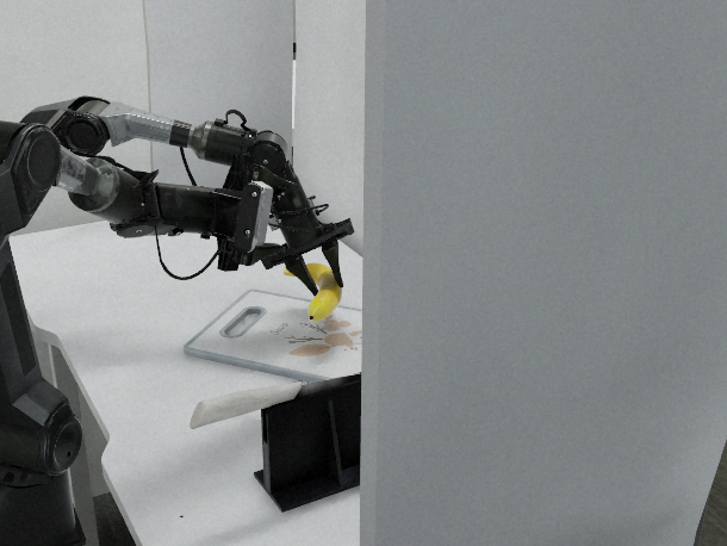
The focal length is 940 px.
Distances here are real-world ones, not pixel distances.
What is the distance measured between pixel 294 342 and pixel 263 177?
347mm

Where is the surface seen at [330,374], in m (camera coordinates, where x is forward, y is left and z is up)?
(1.332, 0.047, -0.145)

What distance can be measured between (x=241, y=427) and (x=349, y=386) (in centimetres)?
21.0

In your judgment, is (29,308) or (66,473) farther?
(29,308)

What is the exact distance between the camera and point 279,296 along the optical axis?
155.9 centimetres

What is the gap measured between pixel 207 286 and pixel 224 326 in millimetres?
174

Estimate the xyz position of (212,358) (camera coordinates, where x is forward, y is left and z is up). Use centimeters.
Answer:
(138.0, 22.3, -12.6)

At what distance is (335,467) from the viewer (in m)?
1.107

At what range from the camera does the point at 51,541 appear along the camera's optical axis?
946 millimetres

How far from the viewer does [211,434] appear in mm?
1214

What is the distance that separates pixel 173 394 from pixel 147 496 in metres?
0.225

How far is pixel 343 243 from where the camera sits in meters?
1.794

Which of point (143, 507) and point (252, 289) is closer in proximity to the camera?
point (143, 507)

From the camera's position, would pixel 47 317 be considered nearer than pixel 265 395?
No

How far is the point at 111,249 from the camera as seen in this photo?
1.756m

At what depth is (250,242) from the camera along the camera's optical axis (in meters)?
1.085

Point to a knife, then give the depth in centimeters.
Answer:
(266,396), 103.8 centimeters

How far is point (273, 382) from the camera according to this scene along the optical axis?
4.375ft
